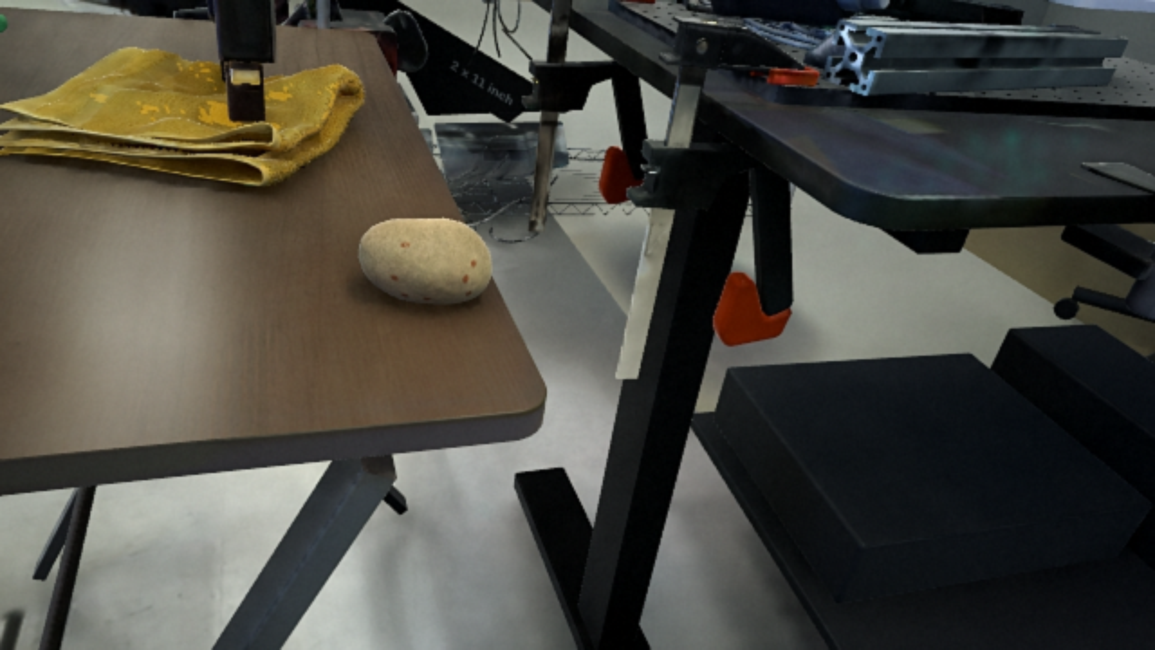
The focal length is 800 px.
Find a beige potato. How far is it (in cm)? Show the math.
Location: (428, 271)
Edge pixels: (359, 261), (490, 261)
Apparent size = 490 - 359 = 131 px
Real size ≈ 6.0 cm
Distance = focal length · real size / apparent size = 800 · 6.0 / 131 = 36.6 cm
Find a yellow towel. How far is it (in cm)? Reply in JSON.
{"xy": [148, 132], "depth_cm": 46.7}
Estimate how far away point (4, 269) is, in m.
0.35
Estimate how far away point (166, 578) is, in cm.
106.2
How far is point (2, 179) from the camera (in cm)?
42.8
